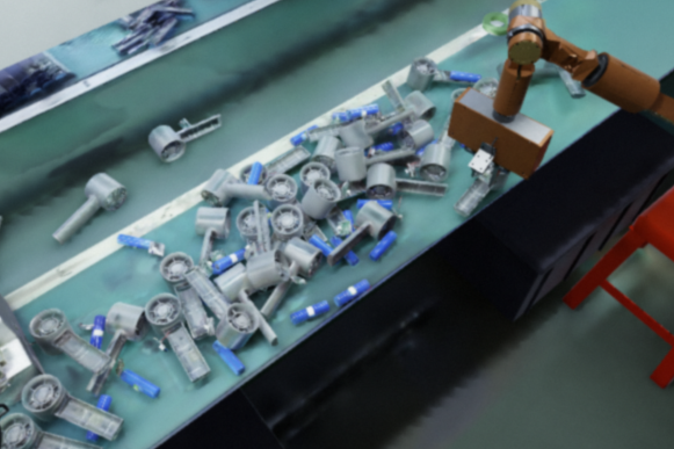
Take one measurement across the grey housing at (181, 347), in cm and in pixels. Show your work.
Real size ≈ 15.1 cm
Opposite edges: (155, 294), (198, 380)
Apparent size = √((198 - 155)² + (380 - 294)²) = 96 px
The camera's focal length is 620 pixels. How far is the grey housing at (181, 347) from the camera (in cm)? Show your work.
Depth = focal length · real size / apparent size = 620 · 15.1 / 96 = 97.5 cm
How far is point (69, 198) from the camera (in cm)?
115.0
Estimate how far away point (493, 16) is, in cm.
144.1
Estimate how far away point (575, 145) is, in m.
1.780
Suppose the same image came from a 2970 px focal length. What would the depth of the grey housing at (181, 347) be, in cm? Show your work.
Depth = focal length · real size / apparent size = 2970 · 15.1 / 96 = 467.2 cm
